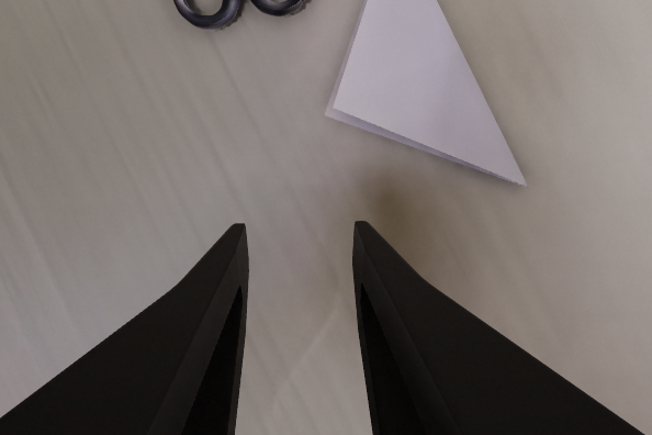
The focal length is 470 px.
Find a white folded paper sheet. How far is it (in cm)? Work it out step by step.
Pixel: (404, 58)
Opposite edges: (329, 116), (462, 51)
Apparent span = √((462 - 329)² + (116 - 51)²) = 148 px
Physical span ≈ 6.9 cm
Depth = focal length × physical span / apparent span = 470 × 6.9 / 148 = 21.9 cm
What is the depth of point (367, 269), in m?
0.094
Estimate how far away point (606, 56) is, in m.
0.226
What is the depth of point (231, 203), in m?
0.215
